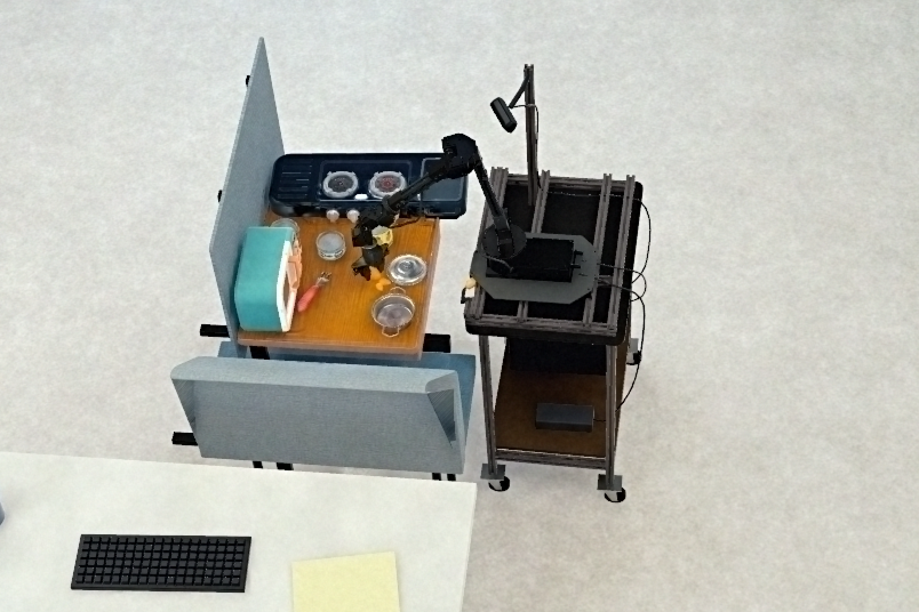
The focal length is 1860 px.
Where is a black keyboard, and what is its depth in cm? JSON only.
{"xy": [103, 555], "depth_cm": 381.9}
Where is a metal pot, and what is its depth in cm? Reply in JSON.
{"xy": [396, 315], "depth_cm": 419.8}
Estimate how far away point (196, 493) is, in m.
3.915
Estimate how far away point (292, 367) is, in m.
4.028
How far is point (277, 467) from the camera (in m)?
4.631
